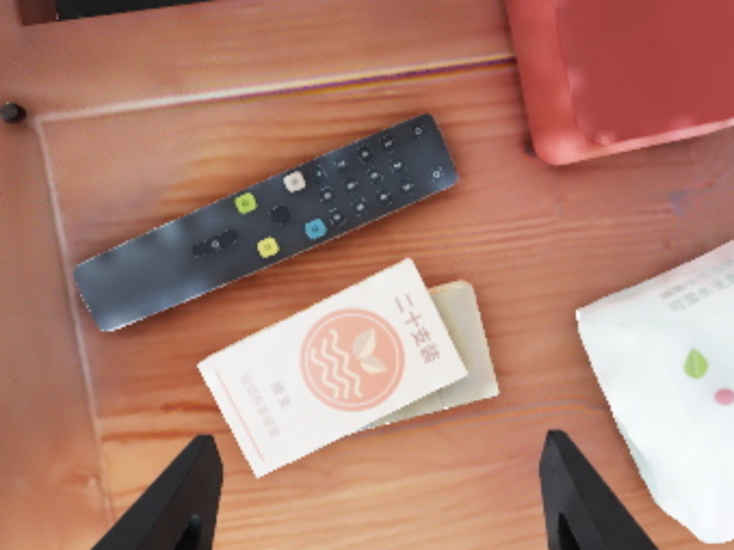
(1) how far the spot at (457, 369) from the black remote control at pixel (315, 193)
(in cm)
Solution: 10
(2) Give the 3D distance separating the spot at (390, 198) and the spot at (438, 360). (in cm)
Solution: 8
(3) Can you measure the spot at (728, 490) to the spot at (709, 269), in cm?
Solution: 8
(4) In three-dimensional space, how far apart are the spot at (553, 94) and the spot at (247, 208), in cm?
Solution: 14
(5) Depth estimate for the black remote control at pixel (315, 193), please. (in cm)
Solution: 25
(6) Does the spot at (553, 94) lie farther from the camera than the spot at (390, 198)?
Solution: No
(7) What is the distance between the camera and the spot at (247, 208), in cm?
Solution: 25
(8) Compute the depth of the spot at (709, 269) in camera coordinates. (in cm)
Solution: 22
